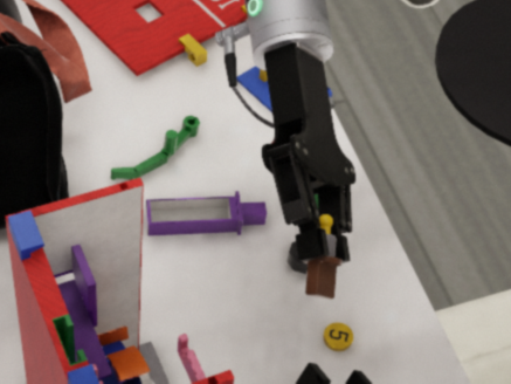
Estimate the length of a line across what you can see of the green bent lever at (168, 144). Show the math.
Physical span ~ 8.8 cm
Edge pixels: (119, 179), (199, 123)
Apparent span = sqrt((199 - 119)**2 + (179 - 123)**2) = 98 px
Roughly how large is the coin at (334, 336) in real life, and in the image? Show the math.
Physical span ~ 2.4 cm
Edge pixels: (322, 336), (352, 336)
Apparent span = 352 - 322 = 30 px
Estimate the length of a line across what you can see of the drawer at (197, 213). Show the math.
Physical span ~ 10.0 cm
Edge pixels: (146, 214), (266, 212)
Apparent span = sqrt((266 - 146)**2 + (214 - 212)**2) = 120 px
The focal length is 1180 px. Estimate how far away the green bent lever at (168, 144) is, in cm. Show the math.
Distance = focal length * physical span / apparent span = 1180 * 8.8 / 98 = 106.0 cm
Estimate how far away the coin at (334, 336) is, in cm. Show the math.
Distance = focal length * physical span / apparent span = 1180 * 2.4 / 30 = 94.4 cm
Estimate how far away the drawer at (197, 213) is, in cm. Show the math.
Distance = focal length * physical span / apparent span = 1180 * 10.0 / 120 = 98.3 cm
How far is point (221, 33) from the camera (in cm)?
86.3
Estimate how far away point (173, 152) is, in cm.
103.1
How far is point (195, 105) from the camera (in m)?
1.078
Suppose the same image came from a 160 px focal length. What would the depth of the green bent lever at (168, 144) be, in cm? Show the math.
Distance = focal length * physical span / apparent span = 160 * 8.8 / 98 = 14.4 cm
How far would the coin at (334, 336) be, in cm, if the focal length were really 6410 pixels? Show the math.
Distance = focal length * physical span / apparent span = 6410 * 2.4 / 30 = 512.8 cm
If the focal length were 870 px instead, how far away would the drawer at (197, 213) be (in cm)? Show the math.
Distance = focal length * physical span / apparent span = 870 * 10.0 / 120 = 72.5 cm
